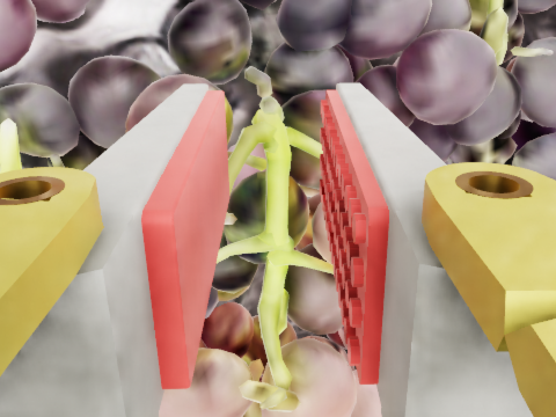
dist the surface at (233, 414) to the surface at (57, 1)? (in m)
0.123 meters

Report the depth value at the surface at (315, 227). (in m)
0.135 meters

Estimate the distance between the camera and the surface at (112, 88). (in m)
0.160 meters

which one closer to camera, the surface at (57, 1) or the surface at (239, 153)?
the surface at (239, 153)

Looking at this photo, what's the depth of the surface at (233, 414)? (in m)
0.148 meters

